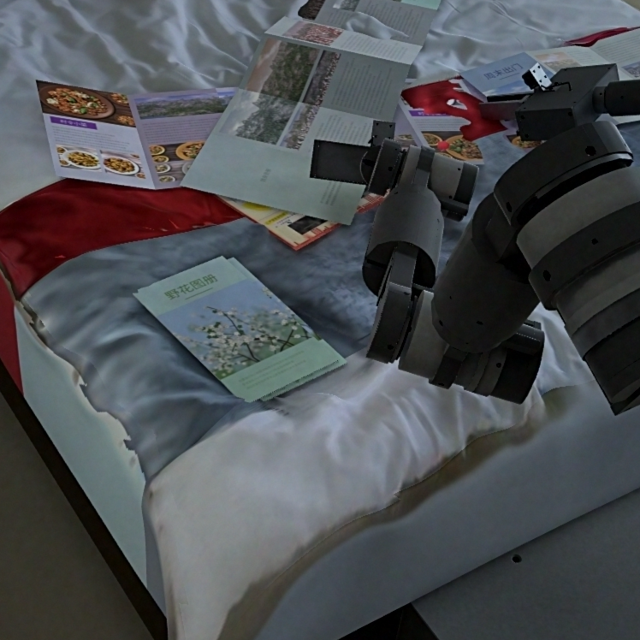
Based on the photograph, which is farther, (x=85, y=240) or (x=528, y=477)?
(x=85, y=240)

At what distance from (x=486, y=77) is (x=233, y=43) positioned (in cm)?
38.1

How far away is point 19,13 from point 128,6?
0.164 m

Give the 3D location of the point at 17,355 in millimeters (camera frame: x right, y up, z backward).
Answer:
(-365, -43, -1467)

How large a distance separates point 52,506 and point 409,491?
764mm

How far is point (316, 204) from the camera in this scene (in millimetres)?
1513

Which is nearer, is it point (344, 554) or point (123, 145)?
point (344, 554)

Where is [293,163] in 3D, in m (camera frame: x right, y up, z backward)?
(-0.035, 0.202, -1.574)

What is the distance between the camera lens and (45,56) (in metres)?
1.750

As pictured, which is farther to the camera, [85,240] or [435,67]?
[435,67]

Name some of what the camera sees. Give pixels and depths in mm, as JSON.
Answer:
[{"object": "folded brochure", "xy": [295, 317], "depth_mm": 1361}, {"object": "cream brochure", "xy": [276, 221], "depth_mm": 1485}, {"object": "purple food brochure", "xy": [162, 157], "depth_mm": 1562}]

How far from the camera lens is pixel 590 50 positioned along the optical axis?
1.905m

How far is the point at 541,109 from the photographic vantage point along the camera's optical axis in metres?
1.588

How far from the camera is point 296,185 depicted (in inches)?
60.60

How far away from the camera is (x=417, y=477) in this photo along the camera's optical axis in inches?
47.66

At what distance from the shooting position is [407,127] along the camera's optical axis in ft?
5.484

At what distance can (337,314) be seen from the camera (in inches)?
54.01

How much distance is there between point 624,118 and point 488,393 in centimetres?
86.5
